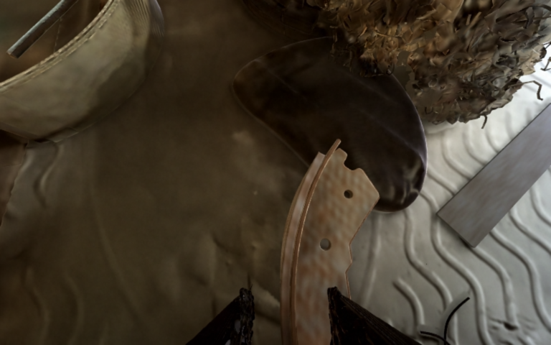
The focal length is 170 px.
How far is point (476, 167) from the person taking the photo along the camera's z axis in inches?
4.76

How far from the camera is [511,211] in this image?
11.2cm

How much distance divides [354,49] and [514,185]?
14.2cm

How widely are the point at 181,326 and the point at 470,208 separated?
190 millimetres

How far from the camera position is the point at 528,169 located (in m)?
0.118

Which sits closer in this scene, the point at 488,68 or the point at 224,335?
the point at 224,335

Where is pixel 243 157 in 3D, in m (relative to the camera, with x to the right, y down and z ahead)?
(-0.023, -0.011, 0.123)

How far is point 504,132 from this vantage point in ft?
0.424

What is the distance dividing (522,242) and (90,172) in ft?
0.945

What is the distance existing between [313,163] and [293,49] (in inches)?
4.18

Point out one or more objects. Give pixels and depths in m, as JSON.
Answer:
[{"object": "grey metal strip", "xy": [483, 208], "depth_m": 0.111}, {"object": "mottled tan brake shoe", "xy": [316, 213], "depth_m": 0.086}, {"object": "black wire", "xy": [451, 314], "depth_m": 0.094}]

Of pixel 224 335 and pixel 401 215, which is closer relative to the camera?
pixel 224 335

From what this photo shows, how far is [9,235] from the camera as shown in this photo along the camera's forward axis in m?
0.105

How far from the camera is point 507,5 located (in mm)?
79

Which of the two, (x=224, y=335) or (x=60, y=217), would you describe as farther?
(x=60, y=217)

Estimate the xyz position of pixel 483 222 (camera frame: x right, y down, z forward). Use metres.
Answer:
(0.132, 0.032, 0.108)

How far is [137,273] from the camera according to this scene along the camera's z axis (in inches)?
3.97

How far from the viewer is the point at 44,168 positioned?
11.9 cm
